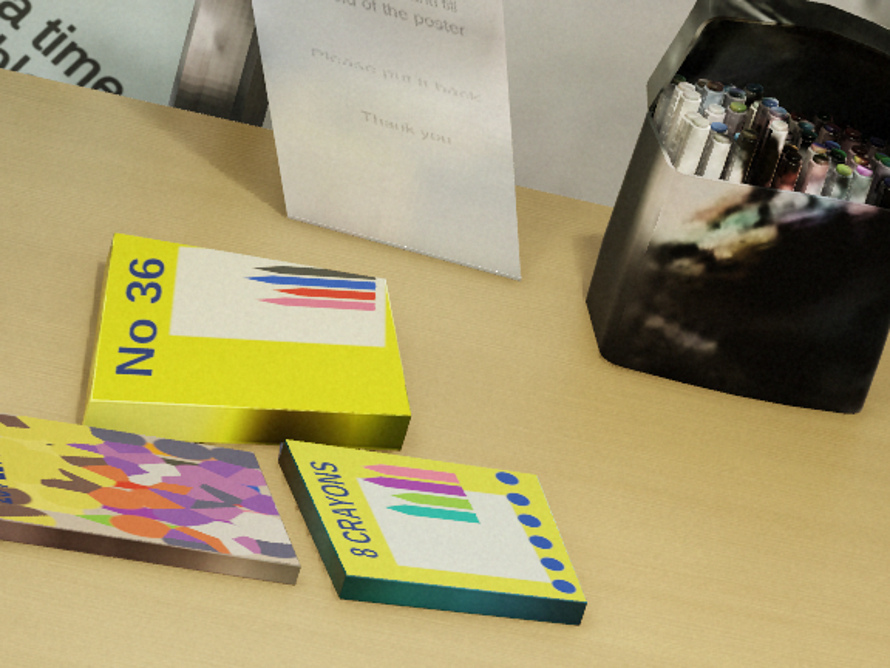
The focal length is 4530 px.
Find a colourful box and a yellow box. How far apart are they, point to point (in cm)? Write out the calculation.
Colourful box: at (135, 472), depth ≈ 263.7 cm
Yellow box: at (152, 350), depth ≈ 275.3 cm
Offset in the image plane ≈ 7.1 cm
Depth offset = 275.3 - 263.7 = 11.6 cm
Straight-line distance = √(offset in the image plane² + depth offset²) = √(7.1² + 11.6²) = 13.6 cm
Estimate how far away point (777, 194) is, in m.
2.938
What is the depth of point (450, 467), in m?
2.748
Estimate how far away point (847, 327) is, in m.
2.982
